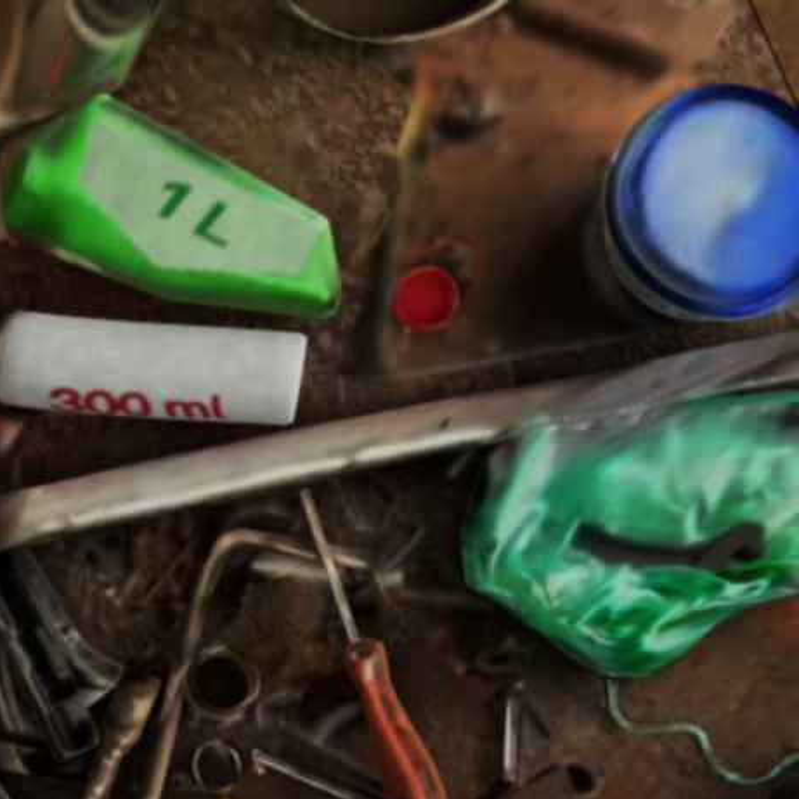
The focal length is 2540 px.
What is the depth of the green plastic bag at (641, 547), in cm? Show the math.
Physical size: about 13.9 cm
Opposite edges: (619, 416), (663, 668)
Apparent size = sqrt((663 - 619)^2 + (668 - 416)^2) = 256 px
Distance from the camera = focal length * physical size / apparent size = 2540 * 13.9 / 256 = 137.9 cm
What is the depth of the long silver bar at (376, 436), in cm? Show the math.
Physical size: about 2.9 cm
Opposite edges: (372, 414), (383, 466)
Apparent size = sqrt((383 - 372)^2 + (466 - 414)^2) = 53 px
Distance from the camera = focal length * physical size / apparent size = 2540 * 2.9 / 53 = 139.0 cm
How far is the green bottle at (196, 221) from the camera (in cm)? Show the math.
Physical size: about 19.1 cm
Opposite edges: (6, 145), (339, 279)
Apparent size = sqrt((339 - 6)^2 + (279 - 145)^2) = 359 px
Distance from the camera = focal length * physical size / apparent size = 2540 * 19.1 / 359 = 135.1 cm
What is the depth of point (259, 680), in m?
1.343
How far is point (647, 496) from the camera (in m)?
1.359
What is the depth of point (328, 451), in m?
1.369
